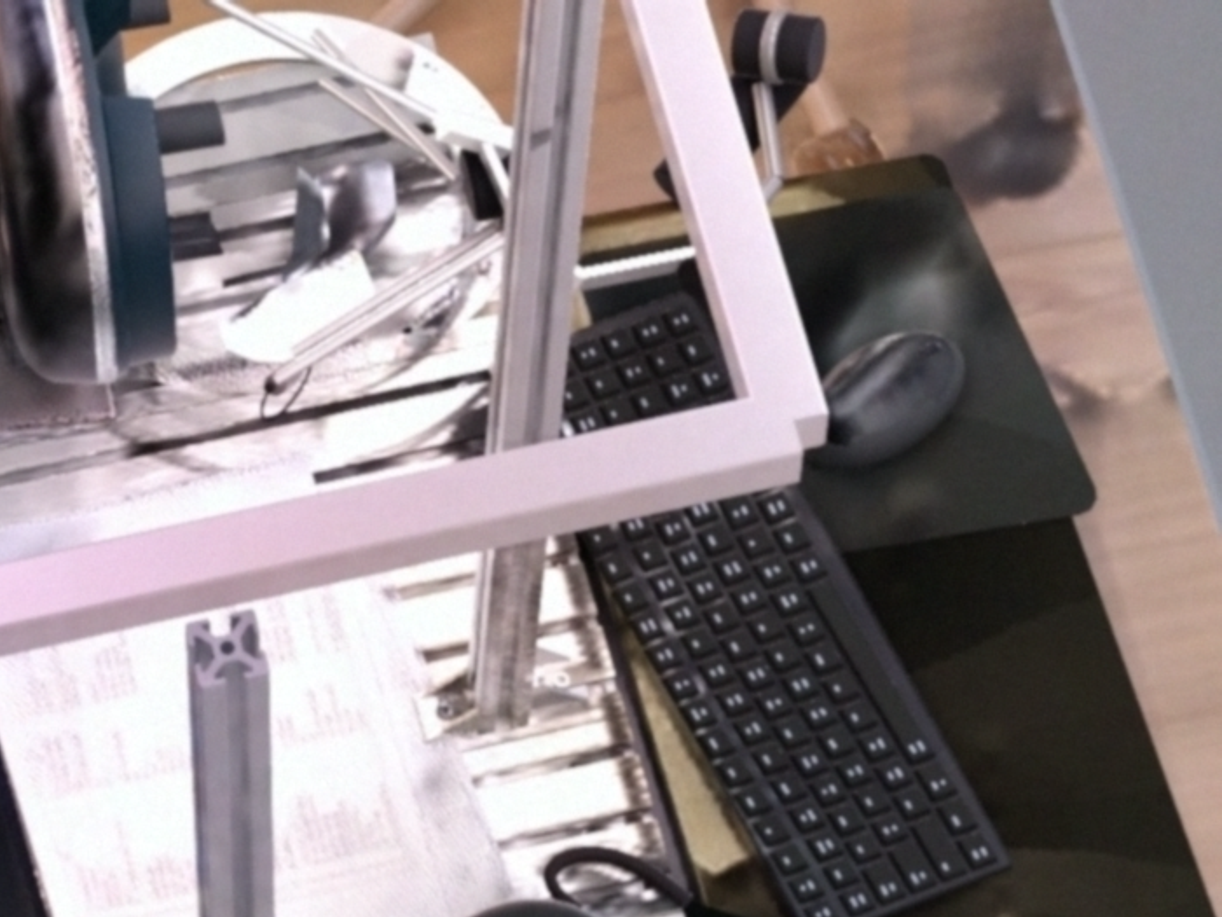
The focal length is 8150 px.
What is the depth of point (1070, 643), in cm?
449.8
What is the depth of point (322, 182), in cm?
457.2
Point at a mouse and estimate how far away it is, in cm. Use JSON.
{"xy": [901, 379], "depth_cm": 452.4}
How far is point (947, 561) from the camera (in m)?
4.520
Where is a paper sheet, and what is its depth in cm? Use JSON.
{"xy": [461, 858], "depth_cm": 443.3}
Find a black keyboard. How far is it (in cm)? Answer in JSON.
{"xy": [830, 727], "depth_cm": 446.9}
